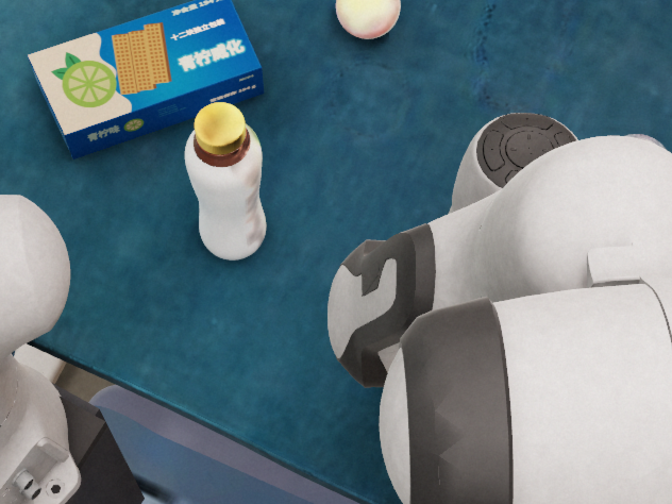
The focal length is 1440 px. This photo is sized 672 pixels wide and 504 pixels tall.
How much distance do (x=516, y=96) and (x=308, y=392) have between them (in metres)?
0.362

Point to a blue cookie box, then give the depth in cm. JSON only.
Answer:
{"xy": [80, 88], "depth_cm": 135.0}

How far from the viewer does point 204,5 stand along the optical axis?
4.549ft

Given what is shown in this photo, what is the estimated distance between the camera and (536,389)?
543 millimetres

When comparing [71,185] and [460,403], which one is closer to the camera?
[460,403]

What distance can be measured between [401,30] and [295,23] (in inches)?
4.17

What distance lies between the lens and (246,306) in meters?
1.317

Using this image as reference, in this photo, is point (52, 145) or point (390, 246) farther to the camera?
point (52, 145)

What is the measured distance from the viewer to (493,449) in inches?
21.25

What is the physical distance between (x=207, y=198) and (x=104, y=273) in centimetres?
16.7

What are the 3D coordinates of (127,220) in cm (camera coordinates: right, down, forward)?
(-19.6, -2.9, 135.1)

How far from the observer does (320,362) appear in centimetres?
129.6

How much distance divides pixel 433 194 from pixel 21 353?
2.905ft

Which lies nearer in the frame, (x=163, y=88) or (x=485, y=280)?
(x=485, y=280)

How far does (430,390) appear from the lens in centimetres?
54.9

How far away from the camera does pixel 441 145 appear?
1.383m

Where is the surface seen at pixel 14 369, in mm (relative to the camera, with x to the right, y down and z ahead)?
(-251, 92, 1128)

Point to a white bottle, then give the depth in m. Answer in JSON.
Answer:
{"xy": [227, 198], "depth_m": 1.210}

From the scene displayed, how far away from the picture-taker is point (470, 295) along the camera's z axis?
744 mm
